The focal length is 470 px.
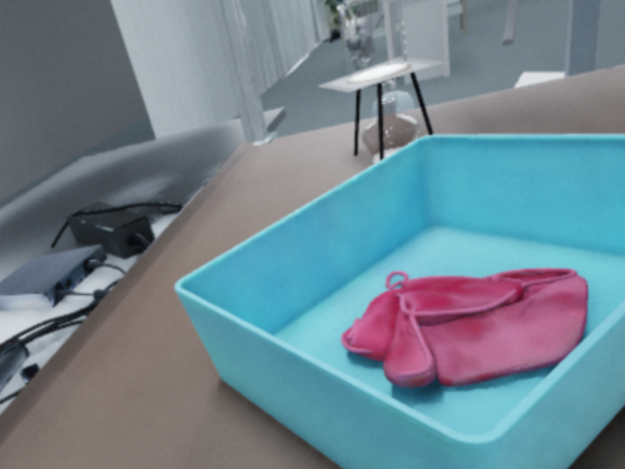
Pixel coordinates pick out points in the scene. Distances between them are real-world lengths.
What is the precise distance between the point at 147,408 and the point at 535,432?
0.277m

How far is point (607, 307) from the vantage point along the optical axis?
419 millimetres

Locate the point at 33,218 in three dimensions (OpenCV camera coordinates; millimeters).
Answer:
(-701, -43, 1048)

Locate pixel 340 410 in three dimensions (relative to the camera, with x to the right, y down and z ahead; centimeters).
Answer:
(1.0, 9.5, 25.9)

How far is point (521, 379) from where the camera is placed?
1.188ft

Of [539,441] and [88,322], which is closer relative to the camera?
[539,441]

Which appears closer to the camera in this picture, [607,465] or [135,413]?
[607,465]

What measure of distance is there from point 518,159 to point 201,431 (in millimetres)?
361

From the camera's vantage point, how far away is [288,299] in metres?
0.445

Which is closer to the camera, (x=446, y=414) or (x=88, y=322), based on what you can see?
(x=446, y=414)

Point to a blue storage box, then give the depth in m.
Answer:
(489,193), 0.526 m

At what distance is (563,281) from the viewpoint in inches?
16.97

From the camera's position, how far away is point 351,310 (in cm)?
45.8

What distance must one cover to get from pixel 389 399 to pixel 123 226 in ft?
1.885

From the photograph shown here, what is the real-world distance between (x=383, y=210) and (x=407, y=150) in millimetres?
63

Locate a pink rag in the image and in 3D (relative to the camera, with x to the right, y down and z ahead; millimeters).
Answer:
[478, 322], at (107, 68, 388)

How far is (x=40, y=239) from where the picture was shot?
890 mm

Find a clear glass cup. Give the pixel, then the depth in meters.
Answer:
(364, 18), 0.695 meters

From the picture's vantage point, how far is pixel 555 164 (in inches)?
18.91

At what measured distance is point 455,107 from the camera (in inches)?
38.11
